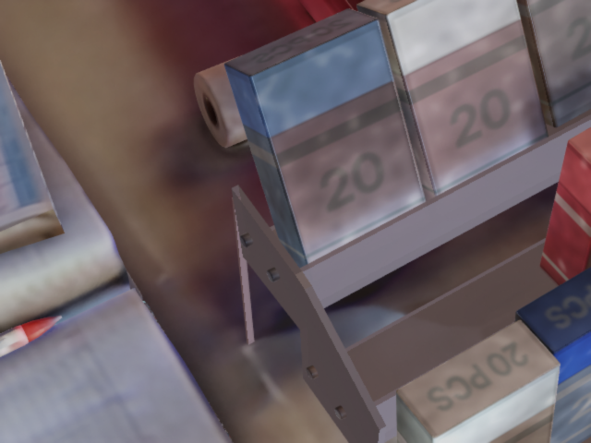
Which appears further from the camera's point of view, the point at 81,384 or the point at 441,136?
the point at 81,384

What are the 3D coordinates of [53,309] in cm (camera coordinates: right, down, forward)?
(-10.3, 3.7, 64.2)

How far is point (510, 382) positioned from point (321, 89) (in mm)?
123

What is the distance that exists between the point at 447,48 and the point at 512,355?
116 millimetres

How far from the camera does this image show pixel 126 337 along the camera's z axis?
63.2 cm

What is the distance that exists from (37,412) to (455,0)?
0.235 meters

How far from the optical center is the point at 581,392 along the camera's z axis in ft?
1.886

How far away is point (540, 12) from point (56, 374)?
9.57 inches

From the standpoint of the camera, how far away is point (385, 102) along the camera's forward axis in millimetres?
557

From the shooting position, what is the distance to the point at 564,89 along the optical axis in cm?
59.2

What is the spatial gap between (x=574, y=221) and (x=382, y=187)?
2.99 inches

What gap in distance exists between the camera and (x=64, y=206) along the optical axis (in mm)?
654

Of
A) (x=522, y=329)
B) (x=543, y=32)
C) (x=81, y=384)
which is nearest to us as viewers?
(x=522, y=329)

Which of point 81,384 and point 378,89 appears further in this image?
point 81,384

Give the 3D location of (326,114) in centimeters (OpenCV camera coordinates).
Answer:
(1.1, -3.9, 54.7)

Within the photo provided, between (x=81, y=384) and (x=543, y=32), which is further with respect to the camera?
(x=81, y=384)

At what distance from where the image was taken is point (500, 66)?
1.884 feet

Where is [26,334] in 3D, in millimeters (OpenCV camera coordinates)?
(-112, 47, 632)

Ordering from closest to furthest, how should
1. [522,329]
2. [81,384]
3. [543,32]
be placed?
[522,329] < [543,32] < [81,384]

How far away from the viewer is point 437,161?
0.574m

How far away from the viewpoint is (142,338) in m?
0.632

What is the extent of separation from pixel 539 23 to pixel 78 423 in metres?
0.243

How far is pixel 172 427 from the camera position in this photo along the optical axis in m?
0.614
